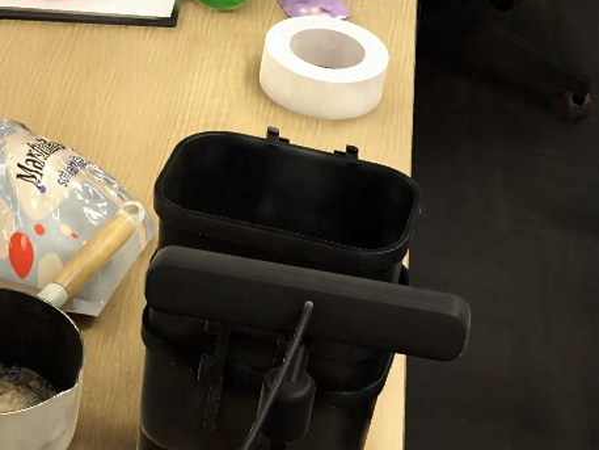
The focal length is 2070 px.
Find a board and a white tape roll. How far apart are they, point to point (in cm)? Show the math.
Board: at (15, 15), depth ≈ 222.6 cm
White tape roll: at (298, 53), depth ≈ 224.3 cm
Offset across the image ≈ 30.6 cm
Depth offset = 224.3 - 222.6 = 1.7 cm
Straight-line distance = √(offset across the image² + depth offset²) = √(30.6² + 1.7²) = 30.6 cm
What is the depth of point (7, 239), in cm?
184.5
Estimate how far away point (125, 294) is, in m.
1.872
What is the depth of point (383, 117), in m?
2.200
